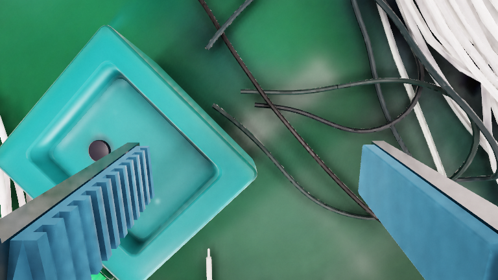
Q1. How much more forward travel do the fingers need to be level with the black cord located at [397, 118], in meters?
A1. 0.100 m more.

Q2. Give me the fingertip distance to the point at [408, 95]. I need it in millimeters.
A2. About 146 mm straight-line.

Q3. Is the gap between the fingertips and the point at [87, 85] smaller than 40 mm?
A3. no

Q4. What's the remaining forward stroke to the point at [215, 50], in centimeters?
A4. Approximately 12.5 cm.

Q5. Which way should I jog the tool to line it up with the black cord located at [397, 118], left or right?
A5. Right.

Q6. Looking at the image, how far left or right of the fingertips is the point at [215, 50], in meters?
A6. For the point at [215, 50]: 0.027 m to the left.

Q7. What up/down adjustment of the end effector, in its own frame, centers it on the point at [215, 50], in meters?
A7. In the gripper's own frame, the vertical correction needed to align with the point at [215, 50] is 0.038 m up.

